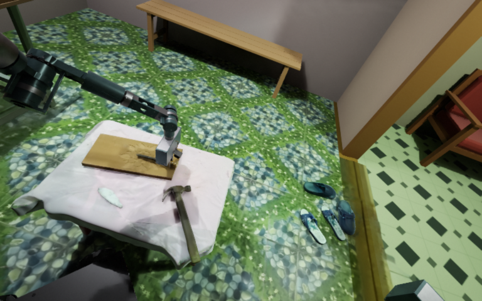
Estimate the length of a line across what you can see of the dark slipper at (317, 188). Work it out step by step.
Real size ≈ 25.7 cm
Edge pixels: (303, 184), (335, 194)
Apparent size = √((335 - 303)² + (194 - 184)²) = 34 px
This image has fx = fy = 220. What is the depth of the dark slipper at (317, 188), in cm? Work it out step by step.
Depth = focal length × real size / apparent size = 220 × 25.7 / 34 = 166.3 cm
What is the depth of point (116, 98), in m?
0.62
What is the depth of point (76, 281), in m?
0.81
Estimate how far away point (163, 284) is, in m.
1.10
